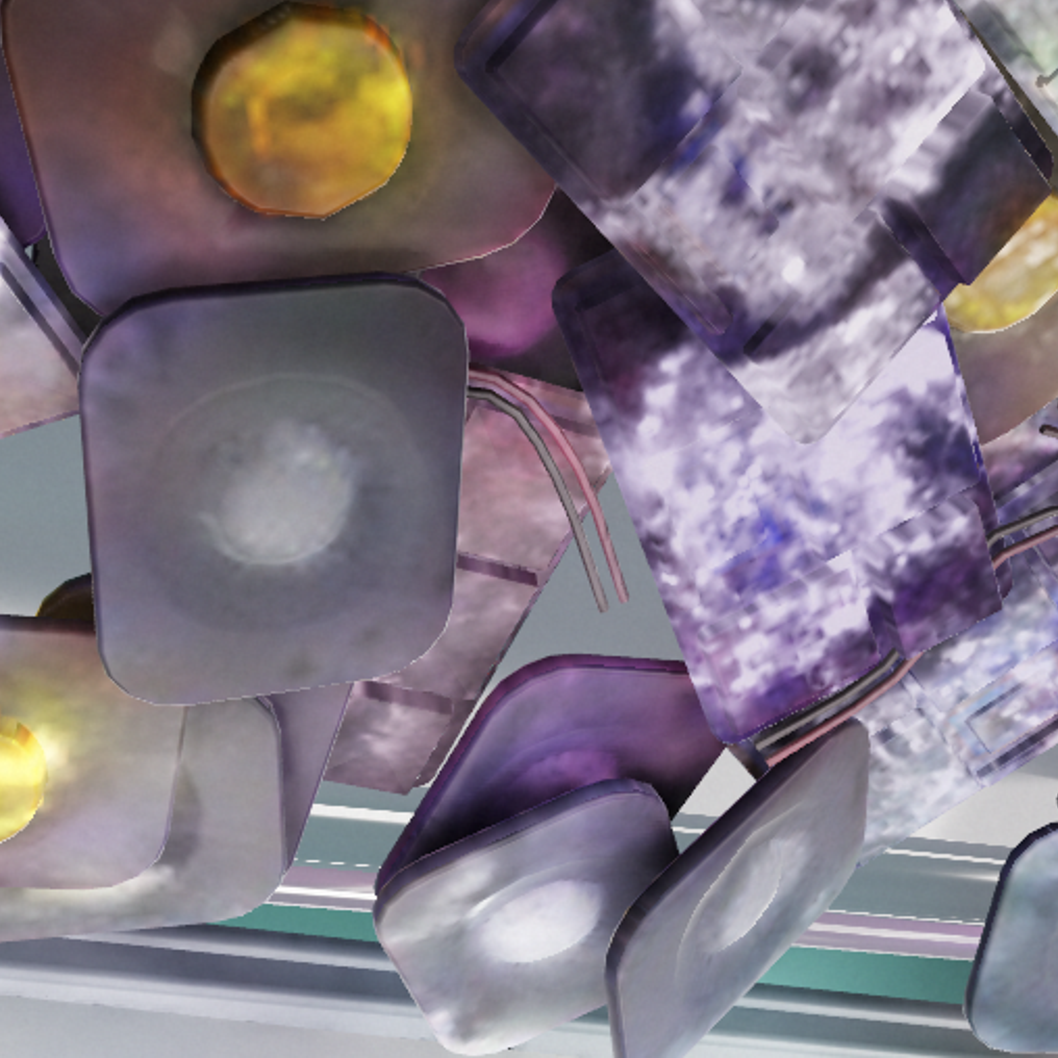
the grey rounded-square plate at (319,490)_width:
3.8 cm
the circuit board at (782,234) z-depth:
18.0 cm
distant one of the silvery-grey square plate at (519,892), the yellow-domed square plate at (269,67):
the silvery-grey square plate
depth reading for the grey rounded-square plate at (319,490):
17.6 cm
